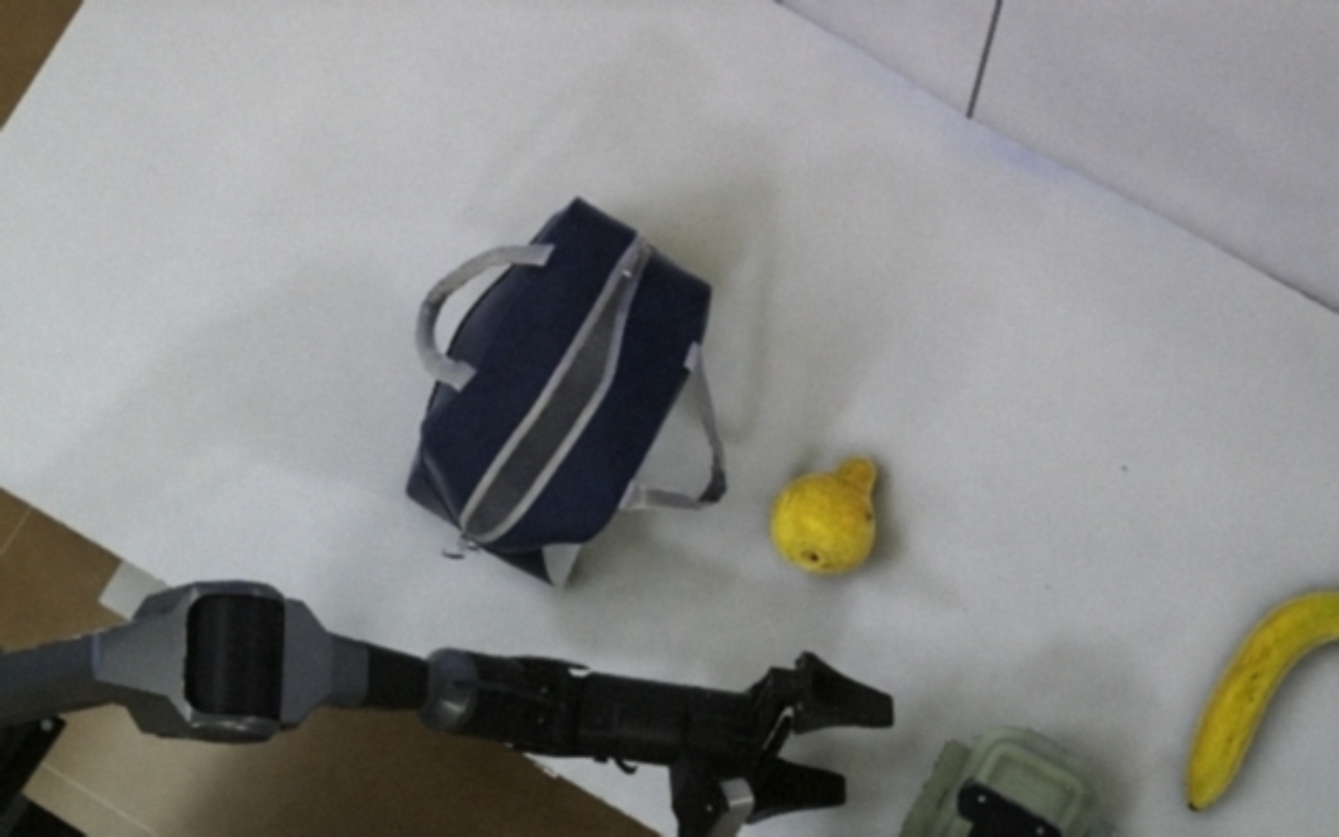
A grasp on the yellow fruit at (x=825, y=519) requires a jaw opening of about 7 centimetres.
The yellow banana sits 274 centimetres from the camera.
